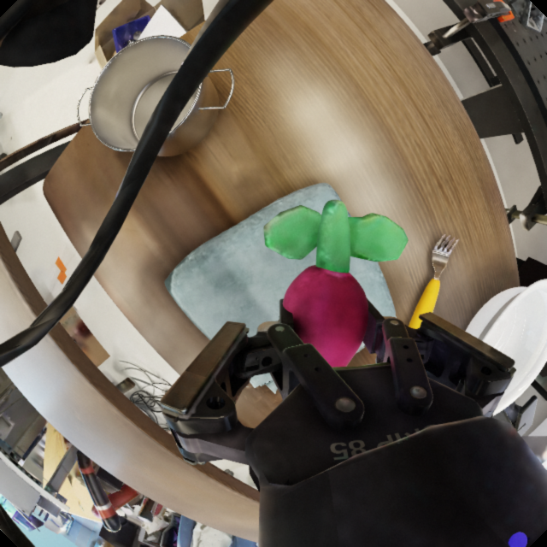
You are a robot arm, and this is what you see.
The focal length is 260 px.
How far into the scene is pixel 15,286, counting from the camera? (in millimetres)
112 millimetres.
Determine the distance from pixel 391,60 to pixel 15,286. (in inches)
14.5 inches.
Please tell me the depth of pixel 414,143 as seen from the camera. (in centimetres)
20.1 centimetres.
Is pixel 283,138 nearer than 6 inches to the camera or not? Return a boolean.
False
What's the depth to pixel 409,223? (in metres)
0.227 metres.
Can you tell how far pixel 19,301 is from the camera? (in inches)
4.6 inches.
